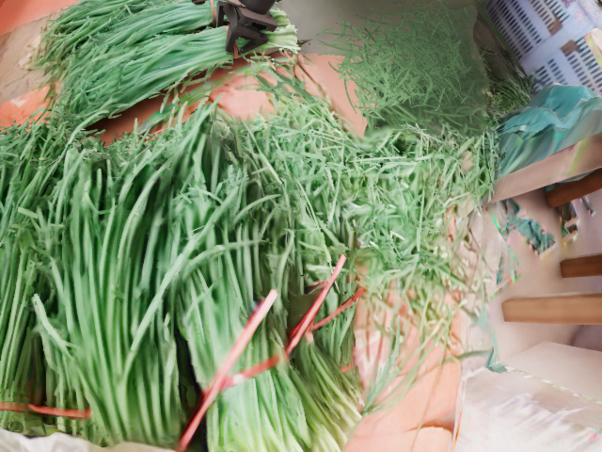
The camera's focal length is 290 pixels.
pixel column 377, row 361 depth - 16.4 inches
farther item, the low stool at column 562, row 165 vs pixel column 98, row 86 - pixel column 98, row 86
measured depth of pixel column 103, row 196 - 9.8 inches
pixel column 25, row 396 distance from lens - 6.1 inches
pixel column 132, row 427 camera depth - 6.7 inches
distance between pixel column 103, row 196 and the low stool at column 562, row 165 - 22.7 inches
